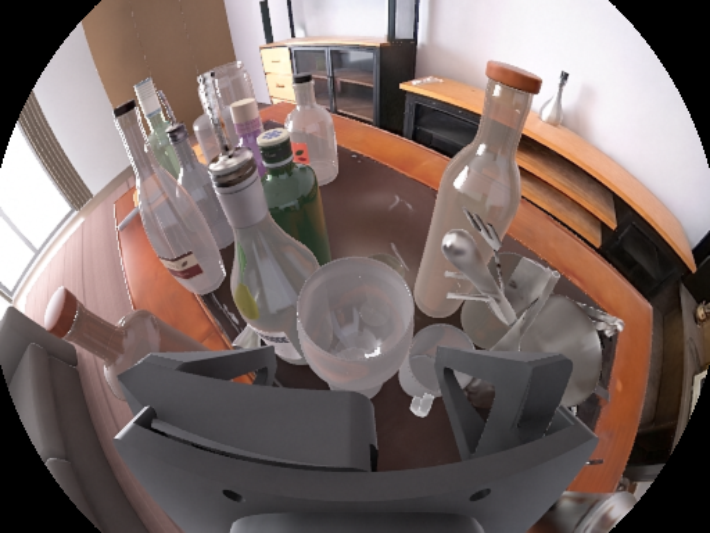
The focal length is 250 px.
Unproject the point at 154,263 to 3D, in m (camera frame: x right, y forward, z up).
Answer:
(-0.402, 0.398, 0.007)

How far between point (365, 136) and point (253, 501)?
2.311ft

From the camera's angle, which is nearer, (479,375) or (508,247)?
(479,375)

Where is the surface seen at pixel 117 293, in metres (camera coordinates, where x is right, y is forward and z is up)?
(-1.505, 1.097, -0.171)

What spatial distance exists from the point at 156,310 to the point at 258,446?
1.475 ft

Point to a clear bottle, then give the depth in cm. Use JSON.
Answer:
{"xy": [172, 243], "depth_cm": 25.7}

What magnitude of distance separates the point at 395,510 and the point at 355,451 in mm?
12

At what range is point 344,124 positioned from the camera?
667mm

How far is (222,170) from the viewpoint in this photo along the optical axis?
0.115 m

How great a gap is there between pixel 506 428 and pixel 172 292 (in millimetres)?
474

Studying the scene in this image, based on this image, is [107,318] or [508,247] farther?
[107,318]

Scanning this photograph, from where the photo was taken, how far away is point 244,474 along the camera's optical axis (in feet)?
0.091

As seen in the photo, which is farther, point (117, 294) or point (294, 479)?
point (117, 294)

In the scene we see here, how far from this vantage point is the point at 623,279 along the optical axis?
343mm

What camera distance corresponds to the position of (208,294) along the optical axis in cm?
35.7

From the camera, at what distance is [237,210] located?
0.135 meters

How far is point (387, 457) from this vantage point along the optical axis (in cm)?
23.4

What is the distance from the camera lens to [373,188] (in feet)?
1.634
